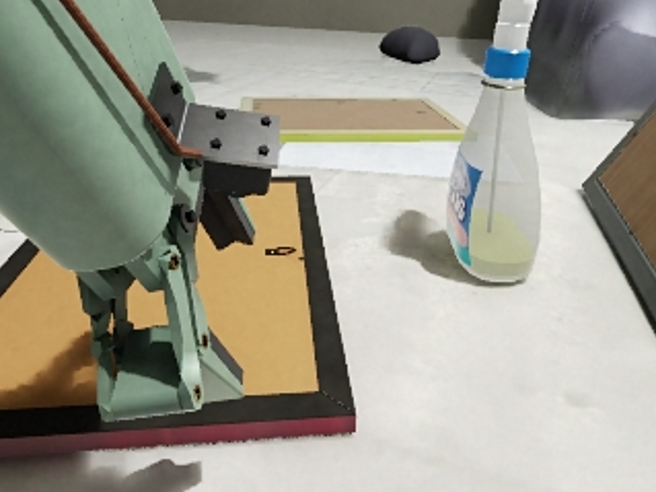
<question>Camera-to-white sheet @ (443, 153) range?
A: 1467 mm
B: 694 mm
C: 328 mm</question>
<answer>B</answer>
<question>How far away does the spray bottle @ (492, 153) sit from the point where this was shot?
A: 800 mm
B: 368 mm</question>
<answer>B</answer>
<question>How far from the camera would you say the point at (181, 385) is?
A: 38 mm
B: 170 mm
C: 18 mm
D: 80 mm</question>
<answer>B</answer>
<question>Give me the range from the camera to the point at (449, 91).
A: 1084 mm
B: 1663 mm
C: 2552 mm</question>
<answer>A</answer>
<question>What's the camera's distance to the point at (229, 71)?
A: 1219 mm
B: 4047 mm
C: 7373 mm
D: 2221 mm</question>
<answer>A</answer>
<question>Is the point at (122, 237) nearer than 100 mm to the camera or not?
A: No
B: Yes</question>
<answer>A</answer>
